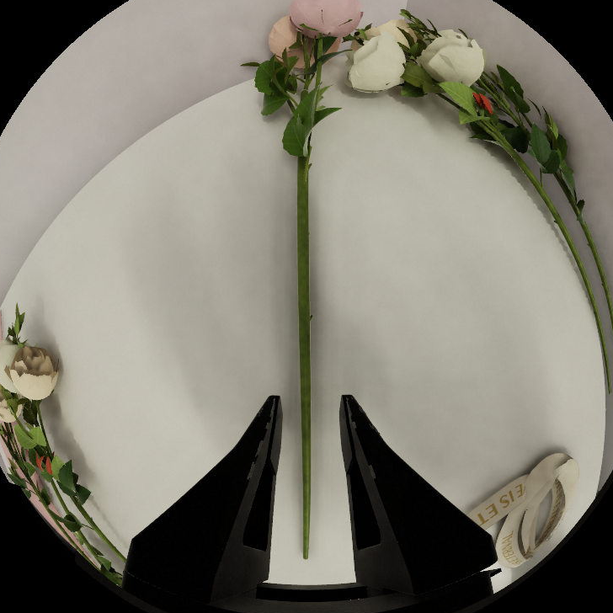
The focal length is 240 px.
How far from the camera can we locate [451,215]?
0.445ft

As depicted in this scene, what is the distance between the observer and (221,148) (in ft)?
0.512

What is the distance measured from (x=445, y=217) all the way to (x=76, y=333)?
1.028 ft

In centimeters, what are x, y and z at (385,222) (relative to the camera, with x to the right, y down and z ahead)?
(4.9, -5.2, 13.8)

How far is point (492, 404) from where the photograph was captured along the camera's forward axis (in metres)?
0.118

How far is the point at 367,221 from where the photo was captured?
139mm

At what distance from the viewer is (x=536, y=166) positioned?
14.4 centimetres

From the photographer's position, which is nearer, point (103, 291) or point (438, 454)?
point (438, 454)

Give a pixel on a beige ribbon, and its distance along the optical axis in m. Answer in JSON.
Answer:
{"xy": [487, 507], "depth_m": 0.097}

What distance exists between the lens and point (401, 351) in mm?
128

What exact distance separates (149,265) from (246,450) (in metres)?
0.148

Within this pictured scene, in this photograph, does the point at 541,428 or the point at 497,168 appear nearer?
the point at 541,428

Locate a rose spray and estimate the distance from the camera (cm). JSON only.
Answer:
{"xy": [304, 31], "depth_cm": 10.5}

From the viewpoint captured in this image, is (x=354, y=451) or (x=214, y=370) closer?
(x=354, y=451)

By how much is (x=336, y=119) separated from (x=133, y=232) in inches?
7.29

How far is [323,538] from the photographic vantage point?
11.5cm

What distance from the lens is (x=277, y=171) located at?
0.487 feet

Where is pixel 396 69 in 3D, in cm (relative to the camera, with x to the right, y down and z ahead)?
(6.7, -17.9, 11.1)

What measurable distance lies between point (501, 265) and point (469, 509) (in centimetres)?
18.4
